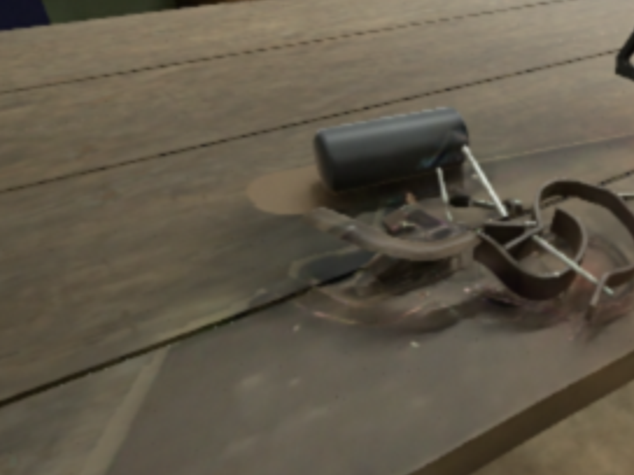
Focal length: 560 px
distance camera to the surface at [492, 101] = 57.9 centimetres
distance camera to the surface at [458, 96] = 59.1 centimetres
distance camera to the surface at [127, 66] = 67.8 centimetres
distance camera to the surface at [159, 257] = 42.8 centimetres
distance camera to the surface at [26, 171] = 52.6 centimetres
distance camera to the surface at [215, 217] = 45.9 centimetres
